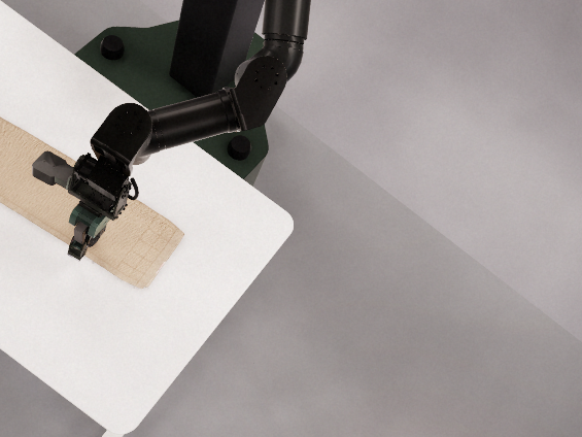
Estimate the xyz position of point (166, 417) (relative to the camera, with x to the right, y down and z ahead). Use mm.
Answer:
(-351, 562, 2405)

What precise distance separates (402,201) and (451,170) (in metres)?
0.245

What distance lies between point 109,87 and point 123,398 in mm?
698

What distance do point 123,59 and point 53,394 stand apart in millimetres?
968

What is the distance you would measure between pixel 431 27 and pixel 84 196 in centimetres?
205.8

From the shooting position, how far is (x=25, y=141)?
1788 millimetres

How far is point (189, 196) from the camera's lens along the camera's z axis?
71.96 inches

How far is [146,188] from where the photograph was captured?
181.3 centimetres

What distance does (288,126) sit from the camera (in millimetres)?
2912

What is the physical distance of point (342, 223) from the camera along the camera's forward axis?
110.27 inches

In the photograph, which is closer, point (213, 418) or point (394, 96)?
point (213, 418)

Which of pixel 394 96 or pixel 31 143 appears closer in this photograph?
pixel 31 143

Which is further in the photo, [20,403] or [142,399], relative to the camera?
[20,403]

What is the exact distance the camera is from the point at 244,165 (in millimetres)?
2424

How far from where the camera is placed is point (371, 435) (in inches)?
99.17

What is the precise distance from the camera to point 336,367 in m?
2.584

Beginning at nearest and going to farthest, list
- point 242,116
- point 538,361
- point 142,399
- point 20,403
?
point 242,116
point 142,399
point 20,403
point 538,361

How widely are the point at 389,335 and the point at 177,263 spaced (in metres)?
1.101

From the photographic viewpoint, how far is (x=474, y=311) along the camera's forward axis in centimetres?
277.6

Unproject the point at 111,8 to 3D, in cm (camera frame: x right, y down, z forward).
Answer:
(-61.7, -72.3, 294.4)

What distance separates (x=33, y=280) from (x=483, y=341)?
1579mm

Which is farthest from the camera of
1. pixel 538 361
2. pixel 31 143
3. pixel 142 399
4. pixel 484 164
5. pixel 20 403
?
pixel 484 164

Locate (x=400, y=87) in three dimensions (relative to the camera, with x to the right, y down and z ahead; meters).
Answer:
(0.402, -0.484, 3.098)
